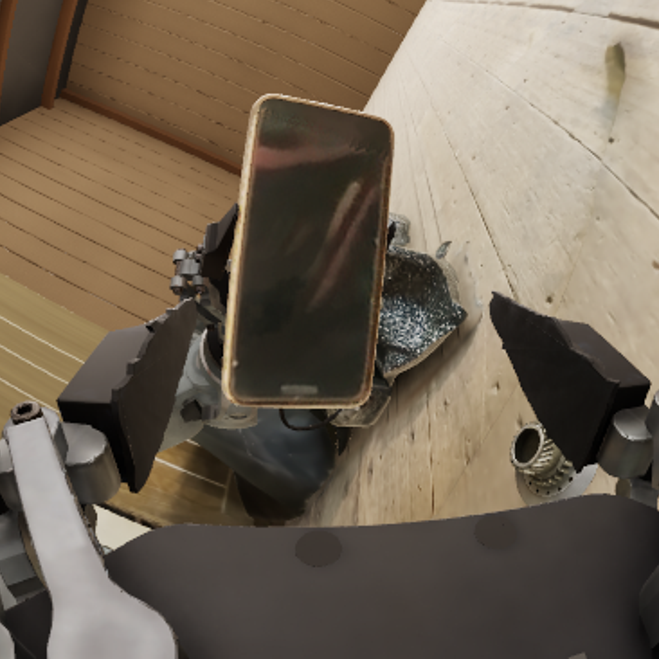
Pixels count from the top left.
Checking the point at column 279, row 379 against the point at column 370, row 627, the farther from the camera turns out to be the point at column 279, row 379.
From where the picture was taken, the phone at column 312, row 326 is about 222 mm away.
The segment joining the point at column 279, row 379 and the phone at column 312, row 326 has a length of 30 mm.
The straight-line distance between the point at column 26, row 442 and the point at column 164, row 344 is 49 mm.
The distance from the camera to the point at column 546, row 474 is 363 mm.
